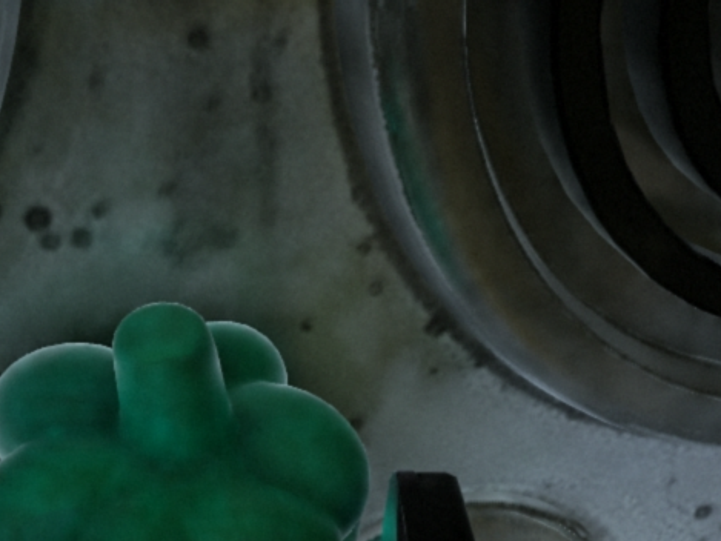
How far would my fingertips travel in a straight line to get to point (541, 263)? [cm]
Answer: Around 5.9 centimetres, I'd say.
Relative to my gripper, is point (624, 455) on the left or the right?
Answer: For point (624, 455), it's right.
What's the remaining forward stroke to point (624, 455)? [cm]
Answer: Approximately 3.4 centimetres.
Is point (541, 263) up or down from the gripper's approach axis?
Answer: Move up.
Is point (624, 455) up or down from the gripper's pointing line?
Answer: Move the gripper down.
